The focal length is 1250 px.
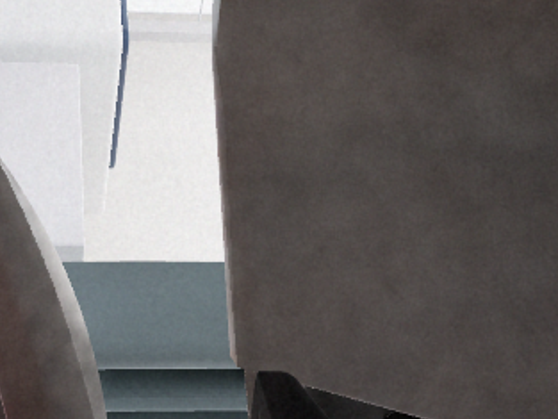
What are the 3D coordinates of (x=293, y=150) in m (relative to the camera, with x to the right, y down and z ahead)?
(0.002, -0.009, 0.184)

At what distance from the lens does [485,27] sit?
0.539 feet

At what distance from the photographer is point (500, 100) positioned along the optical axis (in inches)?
6.53

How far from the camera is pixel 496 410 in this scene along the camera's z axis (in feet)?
0.595

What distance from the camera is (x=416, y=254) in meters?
0.179

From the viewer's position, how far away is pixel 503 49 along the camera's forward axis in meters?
0.164

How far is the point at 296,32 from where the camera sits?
0.587 ft

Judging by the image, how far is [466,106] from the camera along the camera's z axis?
6.63 inches

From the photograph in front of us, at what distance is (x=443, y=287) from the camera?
0.587 ft

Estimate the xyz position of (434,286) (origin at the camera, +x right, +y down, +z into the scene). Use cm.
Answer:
(2.1, 1.1, 17.9)

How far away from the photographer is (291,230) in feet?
0.620

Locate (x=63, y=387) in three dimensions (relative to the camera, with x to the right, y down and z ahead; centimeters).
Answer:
(-1.5, 1.2, 8.5)
